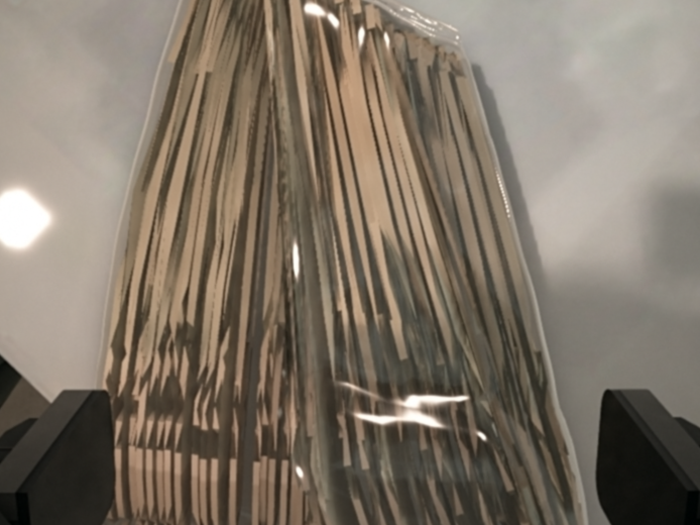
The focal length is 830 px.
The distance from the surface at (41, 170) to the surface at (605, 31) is 20 centimetres.
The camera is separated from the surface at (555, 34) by 29 centimetres.
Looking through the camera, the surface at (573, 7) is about 29 centimetres away.
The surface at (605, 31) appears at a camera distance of 29 centimetres.
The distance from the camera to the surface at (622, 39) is 29 centimetres.
